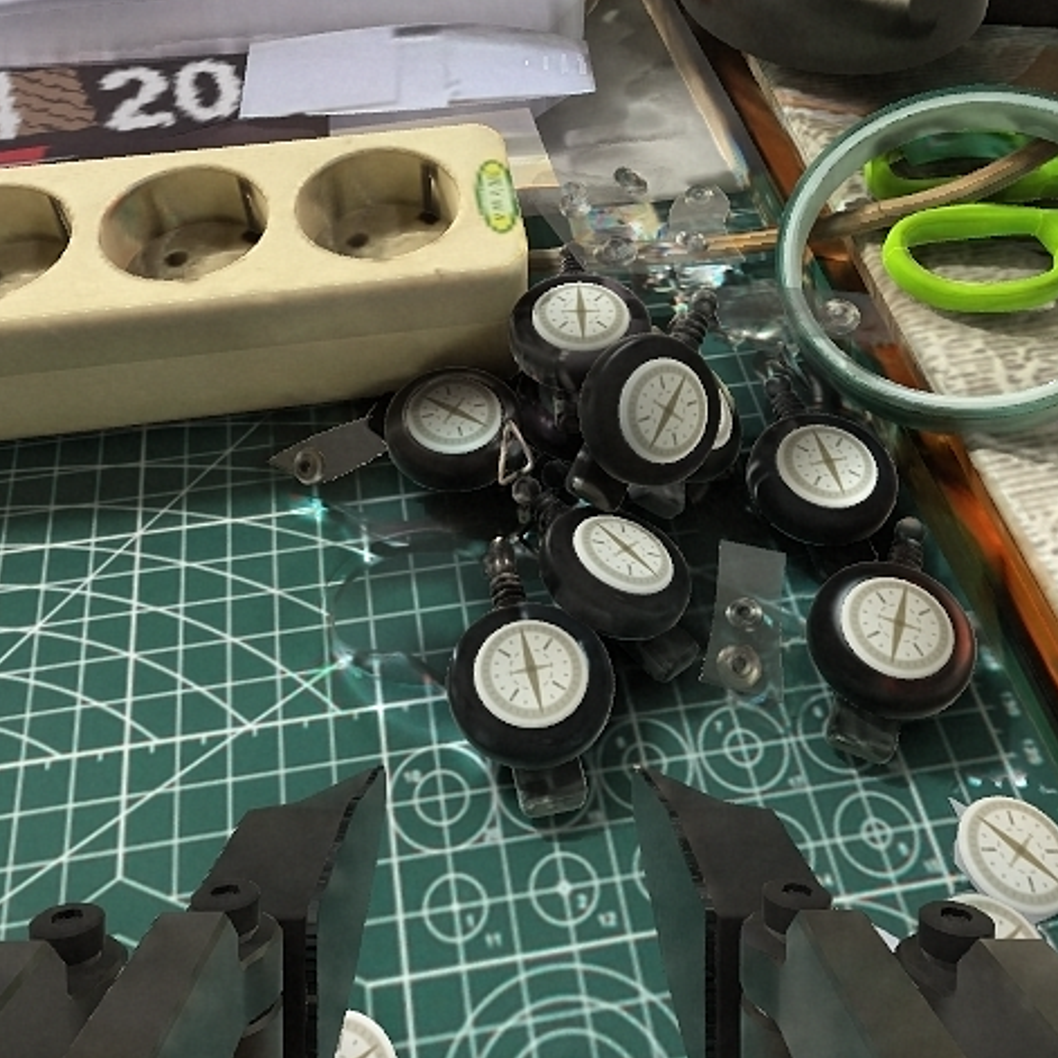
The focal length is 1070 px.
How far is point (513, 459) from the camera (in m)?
0.239
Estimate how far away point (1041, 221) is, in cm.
25.8
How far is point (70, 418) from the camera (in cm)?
25.4
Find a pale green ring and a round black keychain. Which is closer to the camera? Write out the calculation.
Pale green ring: pixel (944, 409), depth ≈ 23.1 cm
Round black keychain: pixel (517, 657), depth ≈ 20.5 cm
Compare the depths: 20.5 < 23.1
Answer: round black keychain
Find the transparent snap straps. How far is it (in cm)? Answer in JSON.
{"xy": [618, 245], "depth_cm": 23.8}
